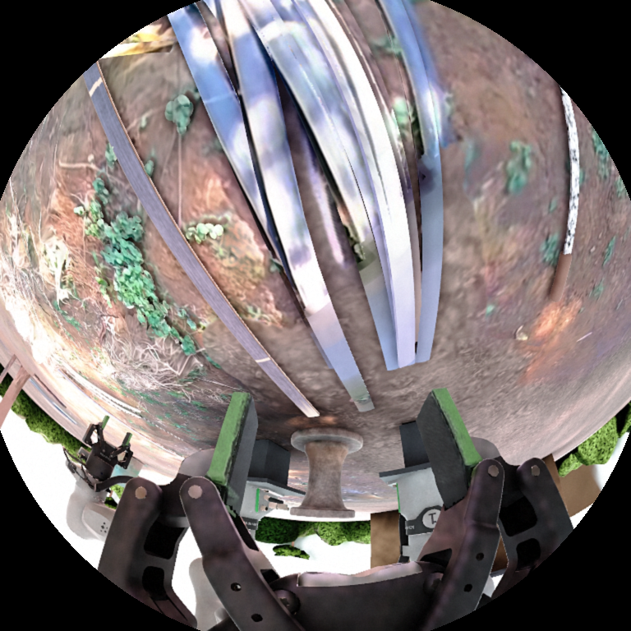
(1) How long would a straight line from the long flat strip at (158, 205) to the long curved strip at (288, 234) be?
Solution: The distance is about 15.4 cm.
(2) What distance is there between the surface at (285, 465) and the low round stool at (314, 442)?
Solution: Somewhere around 20.5 cm.
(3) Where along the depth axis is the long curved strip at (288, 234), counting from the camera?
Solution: Depth: 19.8 cm.
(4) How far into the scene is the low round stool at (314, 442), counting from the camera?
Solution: Roughly 55.0 cm from the viewpoint.
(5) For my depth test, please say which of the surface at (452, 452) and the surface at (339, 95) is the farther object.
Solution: the surface at (339, 95)
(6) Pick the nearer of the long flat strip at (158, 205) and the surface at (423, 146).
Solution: The surface at (423, 146), it seems.
